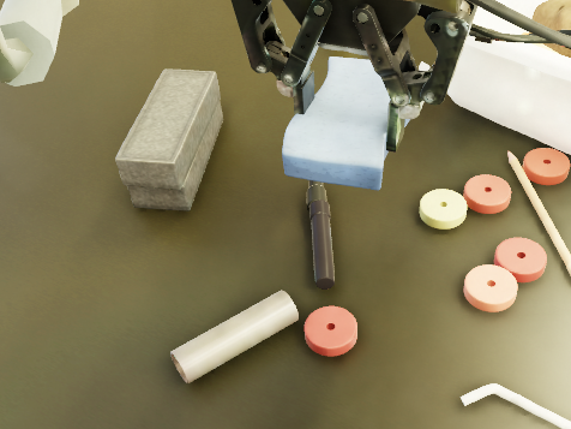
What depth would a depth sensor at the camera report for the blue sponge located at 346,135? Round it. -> 47cm
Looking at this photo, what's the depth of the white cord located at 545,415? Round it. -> 45cm
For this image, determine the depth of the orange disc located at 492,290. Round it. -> 52cm
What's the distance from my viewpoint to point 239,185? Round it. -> 64cm
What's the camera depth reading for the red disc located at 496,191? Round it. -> 59cm
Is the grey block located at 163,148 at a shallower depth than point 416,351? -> Nope
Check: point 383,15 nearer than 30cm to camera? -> Nope
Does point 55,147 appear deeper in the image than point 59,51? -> Nope
